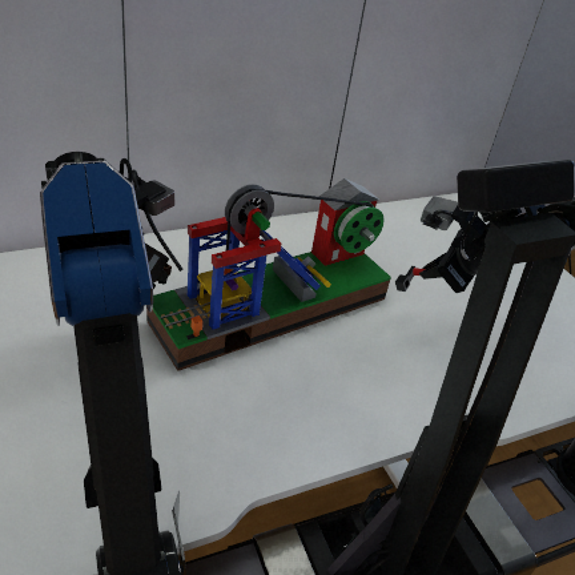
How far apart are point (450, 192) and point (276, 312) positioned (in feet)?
2.190

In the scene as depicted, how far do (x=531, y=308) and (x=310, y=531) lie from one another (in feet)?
1.446

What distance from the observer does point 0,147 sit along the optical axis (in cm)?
92.9

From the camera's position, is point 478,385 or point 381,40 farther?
point 381,40

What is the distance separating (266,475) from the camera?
0.767 metres

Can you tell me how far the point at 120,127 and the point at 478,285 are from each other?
26.98 inches

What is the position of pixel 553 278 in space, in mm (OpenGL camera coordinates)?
(223, 7, -519)

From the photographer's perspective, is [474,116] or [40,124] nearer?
[40,124]

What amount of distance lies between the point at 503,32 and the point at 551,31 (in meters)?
0.121

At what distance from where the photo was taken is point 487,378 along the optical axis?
1.874ft

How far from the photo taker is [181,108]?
1.011 m

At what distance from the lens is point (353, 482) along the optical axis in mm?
1660

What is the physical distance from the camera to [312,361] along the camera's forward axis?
930mm

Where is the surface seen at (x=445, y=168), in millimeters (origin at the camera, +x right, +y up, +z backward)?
(346, 262, -1349)

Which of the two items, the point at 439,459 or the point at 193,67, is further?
the point at 193,67

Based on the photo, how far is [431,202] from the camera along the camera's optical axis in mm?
888

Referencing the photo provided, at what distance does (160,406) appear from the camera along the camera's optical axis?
828mm
